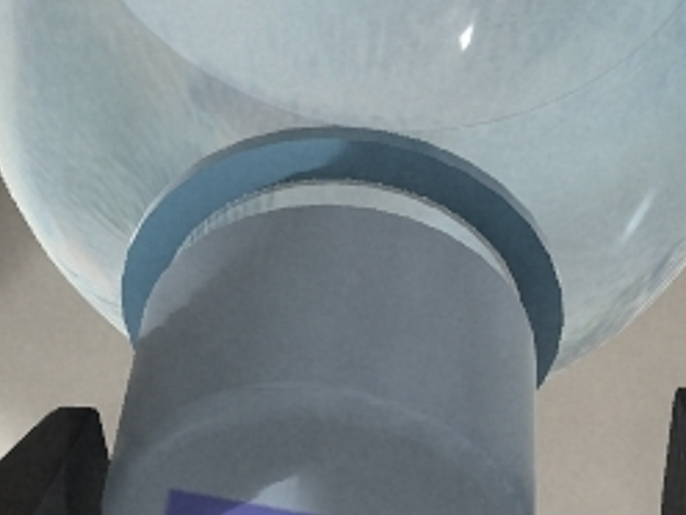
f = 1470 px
Question: Can you tell if the surface at <554, 289> is closer to the camera than the surface at <441, 411>?
Answer: no

Question: How far away from the viewer does the surface at <496, 311> sit? (Unit: cm) Reply in plain English.
Answer: Roughly 9.8cm from the viewpoint.

Question: Depth estimate for the surface at <388, 447>, please. (Unit: cm) Reply in plain English.
Answer: Estimated at 8.7cm.

Question: How much distance separates the camera from the surface at <438, 380>? (Unit: cm) Reply in plain English.
Answer: About 8.9cm from the camera.

Question: How far from the camera would you say the surface at <313, 236> is? (Unit: cm) Reply in plain English.
Answer: Roughly 9.6cm.

Question: How far does the surface at <161, 314> lie from the point of view of this shot? (Unit: cm) Reply in plain English.
Answer: That's 9.9cm.

